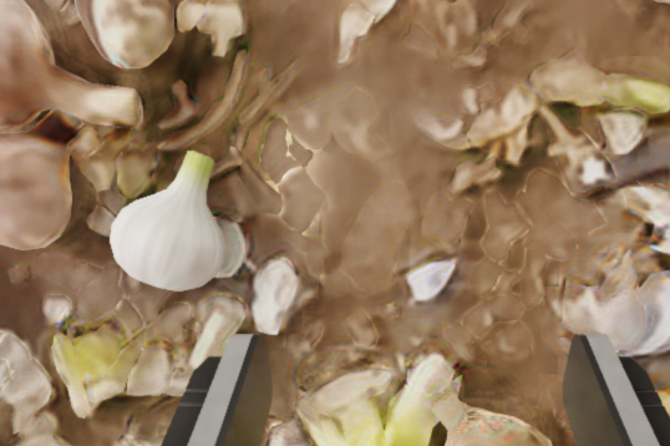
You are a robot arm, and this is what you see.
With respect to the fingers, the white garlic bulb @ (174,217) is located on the left.
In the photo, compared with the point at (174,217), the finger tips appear lower.
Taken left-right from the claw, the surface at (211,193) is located 10 centimetres left.
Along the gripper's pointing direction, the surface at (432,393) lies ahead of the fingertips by 8 centimetres.
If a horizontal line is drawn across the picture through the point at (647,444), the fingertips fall above it.
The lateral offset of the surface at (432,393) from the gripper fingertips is 1 centimetre right.
